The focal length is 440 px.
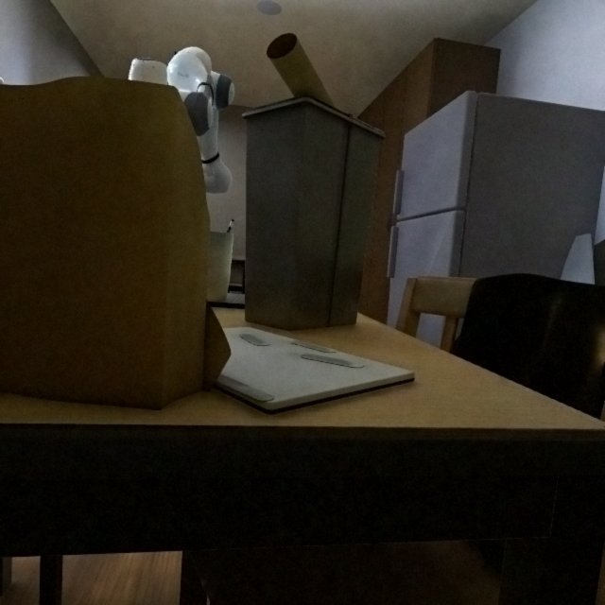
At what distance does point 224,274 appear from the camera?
0.957m

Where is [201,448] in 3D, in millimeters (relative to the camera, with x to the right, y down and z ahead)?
(-63, 92, 275)

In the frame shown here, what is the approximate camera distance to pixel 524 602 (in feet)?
1.209

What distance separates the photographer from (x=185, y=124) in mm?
306

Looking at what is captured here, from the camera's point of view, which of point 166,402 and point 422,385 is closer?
point 166,402

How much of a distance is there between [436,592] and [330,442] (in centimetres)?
43.3

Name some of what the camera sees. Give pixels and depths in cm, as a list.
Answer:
- white square slab (297, 372): 41.1 cm
- grey tall bin (315, 235): 71.5 cm
- tan roll (300, 67): 62.1 cm

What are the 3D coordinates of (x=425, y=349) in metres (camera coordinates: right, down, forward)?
(0.181, 0.068, 0.642)

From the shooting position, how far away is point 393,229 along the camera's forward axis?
254.4cm

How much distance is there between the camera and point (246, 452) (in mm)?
279

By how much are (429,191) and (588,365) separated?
1.735m

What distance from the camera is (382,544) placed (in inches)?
26.19

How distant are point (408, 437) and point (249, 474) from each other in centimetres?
11.3

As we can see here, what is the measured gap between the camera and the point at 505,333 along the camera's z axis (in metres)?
0.722

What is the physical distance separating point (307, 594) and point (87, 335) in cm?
45.1

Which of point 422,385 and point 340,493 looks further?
point 422,385

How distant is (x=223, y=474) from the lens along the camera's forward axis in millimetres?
276

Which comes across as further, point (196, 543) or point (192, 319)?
point (192, 319)
